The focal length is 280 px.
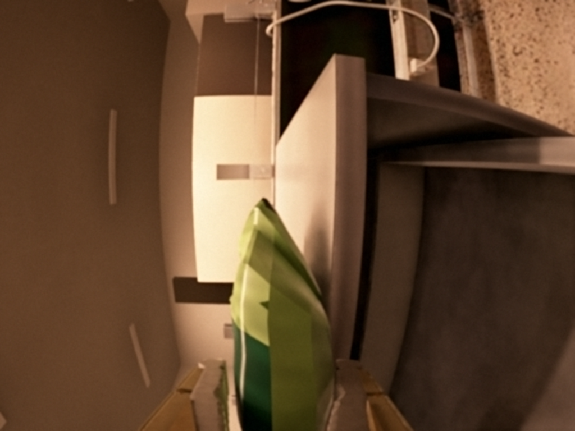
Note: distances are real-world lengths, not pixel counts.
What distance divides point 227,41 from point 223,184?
0.625 m

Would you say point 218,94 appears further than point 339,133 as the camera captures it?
Yes

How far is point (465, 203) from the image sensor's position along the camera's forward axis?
31.8 cm

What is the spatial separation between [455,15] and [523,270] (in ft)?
3.275

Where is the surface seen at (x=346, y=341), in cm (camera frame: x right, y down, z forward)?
(4.1, 8.7, 17.4)

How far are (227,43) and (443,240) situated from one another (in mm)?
1115

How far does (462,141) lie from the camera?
268 mm

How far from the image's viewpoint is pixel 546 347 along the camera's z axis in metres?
0.163

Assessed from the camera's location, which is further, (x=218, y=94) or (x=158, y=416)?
(x=218, y=94)

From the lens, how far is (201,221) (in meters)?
1.105

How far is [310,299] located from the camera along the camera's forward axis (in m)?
0.145

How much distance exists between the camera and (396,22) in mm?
687

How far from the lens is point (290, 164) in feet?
1.290

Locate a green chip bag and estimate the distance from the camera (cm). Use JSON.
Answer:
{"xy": [285, 390], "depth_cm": 10.3}

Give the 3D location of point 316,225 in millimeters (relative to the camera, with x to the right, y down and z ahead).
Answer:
(22, 7, 209)

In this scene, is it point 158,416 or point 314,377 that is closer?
point 158,416

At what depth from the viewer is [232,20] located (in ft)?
2.311

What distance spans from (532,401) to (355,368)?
247 mm
